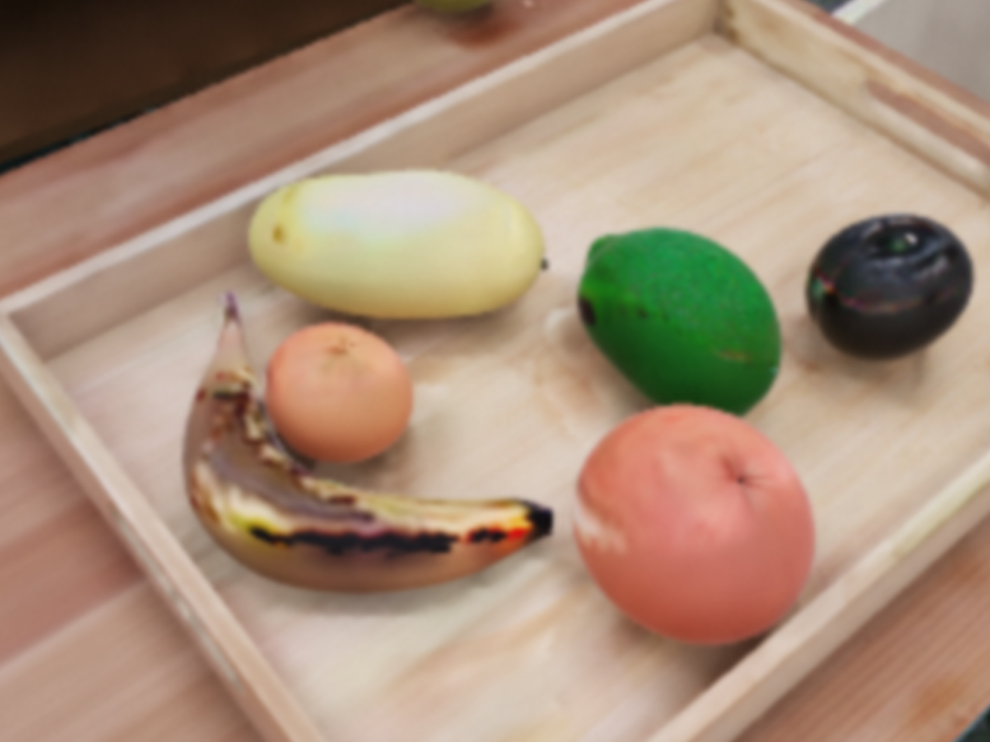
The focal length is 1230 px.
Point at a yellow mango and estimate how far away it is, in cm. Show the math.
Location: (414, 218)
Edges: (249, 245), (544, 245)
Size in pixels = 544 − 249 = 295 px
Real size ≈ 11.7 cm
Distance from the camera = focal length × real size / size in pixels = 1230 × 11.7 / 295 = 48.8 cm
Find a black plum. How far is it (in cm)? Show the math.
Location: (865, 271)
Edges: (829, 344), (946, 227)
Size in pixels = √((946 − 829)² + (344 − 227)²) = 165 px
Real size ≈ 6.2 cm
Distance from the camera = focal length × real size / size in pixels = 1230 × 6.2 / 165 = 46.2 cm
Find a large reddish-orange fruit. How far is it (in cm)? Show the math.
Location: (694, 502)
Edges: (573, 525), (815, 525)
Size in pixels = 815 − 573 = 242 px
Real size ≈ 7.5 cm
Distance from the camera = focal length × real size / size in pixels = 1230 × 7.5 / 242 = 38.1 cm
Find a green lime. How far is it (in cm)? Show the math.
Location: (680, 320)
Edges: (577, 301), (783, 336)
Size in pixels = √((783 − 577)² + (336 − 301)²) = 209 px
Real size ≈ 7.7 cm
Distance from the camera = focal length × real size / size in pixels = 1230 × 7.7 / 209 = 45.3 cm
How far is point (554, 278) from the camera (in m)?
0.531
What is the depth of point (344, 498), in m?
0.411
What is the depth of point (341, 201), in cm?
48.0
